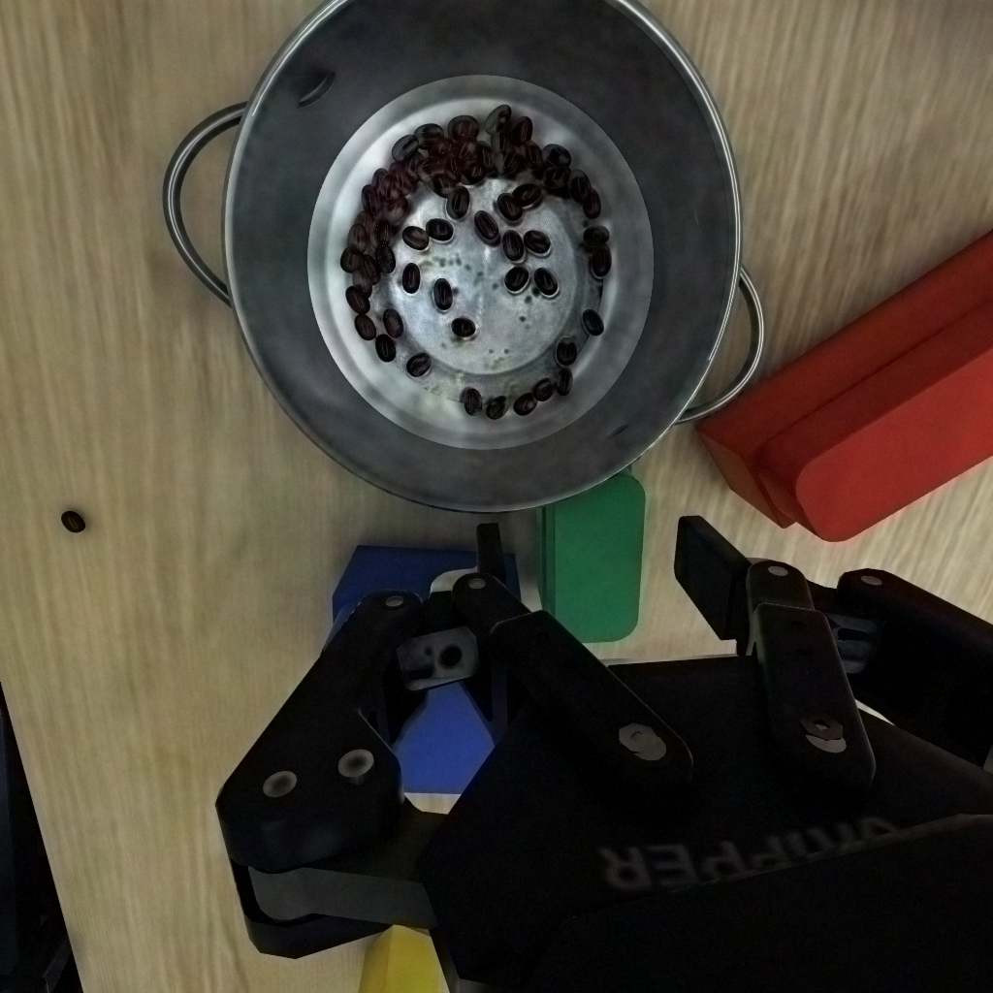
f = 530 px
Lining the jaws up with the surface at x=400, y=404 requires a translation of 2.4 in left and 1.6 in up.
In the gripper's frame, the surface at x=73, y=803 sits relative to its pointing line, up or down, at 5.8 in down.
The side of the gripper that the surface at x=48, y=580 is on is the left.
Looking down the gripper's axis, the fingertips are behind the surface at x=48, y=580 by 1.4 in.
In the pointing direction, the distance still to close between the jaws and the surface at x=400, y=404 is 1.2 in.
Compared with the jaws, the surface at x=73, y=803 is off to the left.
On the wrist cam picture, the surface at x=48, y=580 is away from where the fingers aim, vertically, by 1.2 in down.
